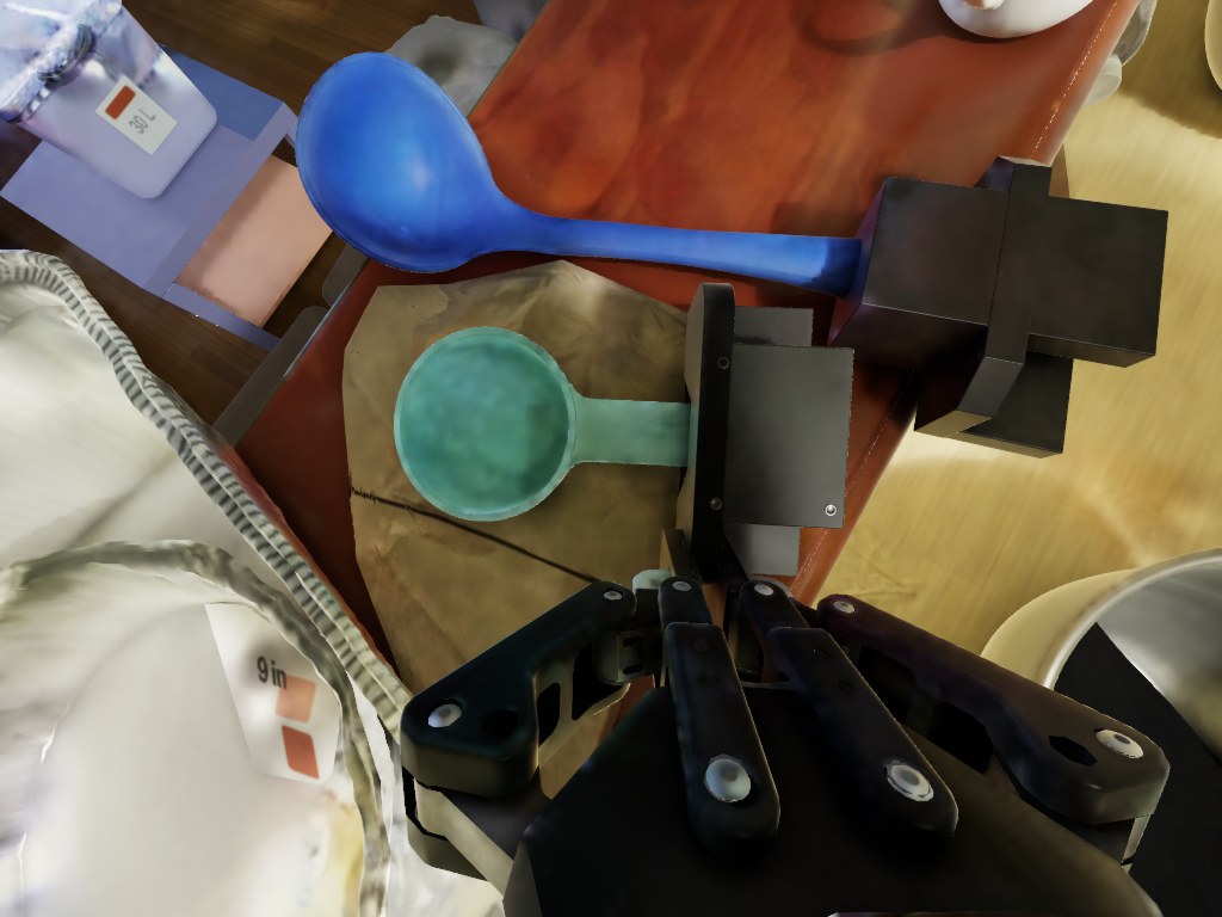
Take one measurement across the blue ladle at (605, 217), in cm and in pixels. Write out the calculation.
Actual size ≈ 30.5 cm
Endpoints: (294, 151), (1157, 334)
Apparent size = √((1157 − 294)² + (334 − 151)²) = 882 px
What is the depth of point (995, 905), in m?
0.056
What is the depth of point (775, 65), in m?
0.230
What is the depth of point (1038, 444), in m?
0.170
